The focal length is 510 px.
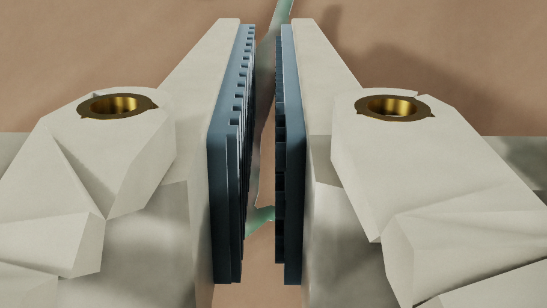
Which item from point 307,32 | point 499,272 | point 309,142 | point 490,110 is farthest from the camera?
point 490,110

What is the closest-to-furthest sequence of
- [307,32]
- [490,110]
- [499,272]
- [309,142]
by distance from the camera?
[499,272] < [309,142] < [307,32] < [490,110]

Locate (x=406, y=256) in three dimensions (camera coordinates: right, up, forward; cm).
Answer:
(0.7, -0.5, 2.6)

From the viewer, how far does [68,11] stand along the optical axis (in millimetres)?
126

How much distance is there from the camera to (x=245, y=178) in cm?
6.9

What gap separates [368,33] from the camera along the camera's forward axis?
12.4cm

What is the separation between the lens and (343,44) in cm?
12.4

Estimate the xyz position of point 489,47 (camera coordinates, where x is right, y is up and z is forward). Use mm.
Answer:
(51, 25, 124)

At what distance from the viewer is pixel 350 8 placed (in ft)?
0.409

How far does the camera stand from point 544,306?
0.069ft

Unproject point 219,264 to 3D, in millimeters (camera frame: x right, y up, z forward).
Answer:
(-6, -12, 58)

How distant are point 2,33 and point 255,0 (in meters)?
0.063

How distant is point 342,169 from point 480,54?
99 millimetres

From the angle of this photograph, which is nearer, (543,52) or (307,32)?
(307,32)

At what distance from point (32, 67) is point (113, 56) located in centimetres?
2.0

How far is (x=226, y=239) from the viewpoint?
5.6cm

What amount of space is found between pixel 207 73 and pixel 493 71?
0.083 metres

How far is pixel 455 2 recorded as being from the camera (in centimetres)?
12.5

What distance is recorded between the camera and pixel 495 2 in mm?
125

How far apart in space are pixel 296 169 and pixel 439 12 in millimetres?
89

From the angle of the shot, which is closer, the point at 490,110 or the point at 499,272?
the point at 499,272

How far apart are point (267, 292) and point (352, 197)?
86mm

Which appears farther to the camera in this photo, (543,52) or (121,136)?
(543,52)
